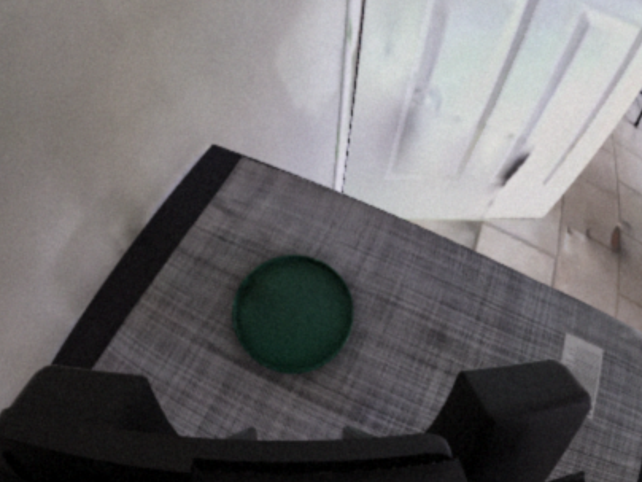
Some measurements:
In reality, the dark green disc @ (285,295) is 9 cm wide.
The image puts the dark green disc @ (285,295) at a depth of 28 cm.
